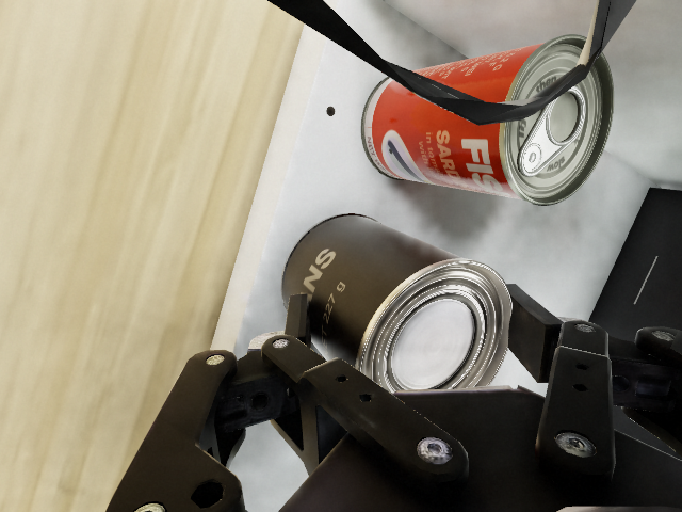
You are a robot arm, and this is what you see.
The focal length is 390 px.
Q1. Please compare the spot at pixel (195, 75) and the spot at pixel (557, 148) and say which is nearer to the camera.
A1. The spot at pixel (557, 148)

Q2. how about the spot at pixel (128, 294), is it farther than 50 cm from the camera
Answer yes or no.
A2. No

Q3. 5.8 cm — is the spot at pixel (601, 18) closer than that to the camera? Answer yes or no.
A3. No

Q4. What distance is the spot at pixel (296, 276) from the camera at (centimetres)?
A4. About 17.4 cm

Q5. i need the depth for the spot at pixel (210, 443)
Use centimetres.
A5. About 8.9 cm

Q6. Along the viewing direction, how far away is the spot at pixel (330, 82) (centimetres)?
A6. About 18.3 cm

